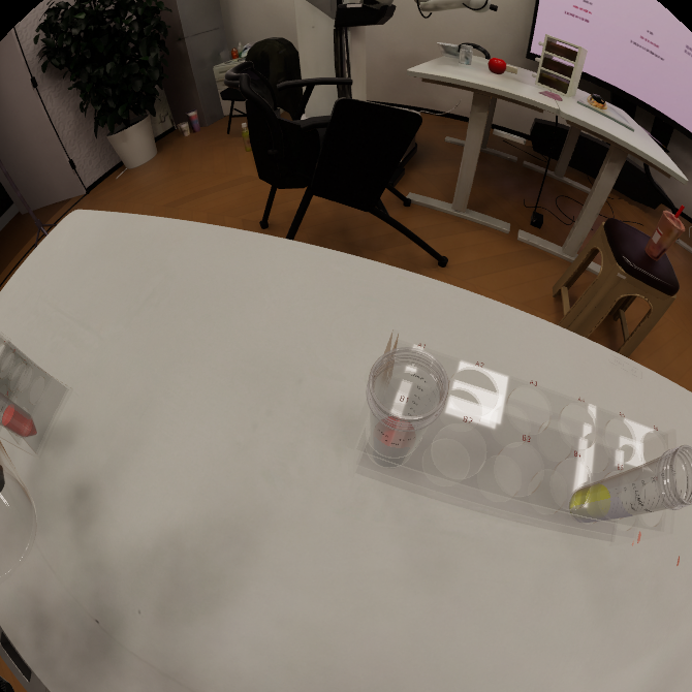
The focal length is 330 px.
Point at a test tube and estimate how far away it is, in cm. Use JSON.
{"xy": [400, 407], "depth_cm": 17.4}
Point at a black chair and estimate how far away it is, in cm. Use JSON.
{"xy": [334, 152], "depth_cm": 69.9}
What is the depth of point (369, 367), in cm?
25.9
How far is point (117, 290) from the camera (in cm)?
31.8
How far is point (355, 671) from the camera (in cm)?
14.9
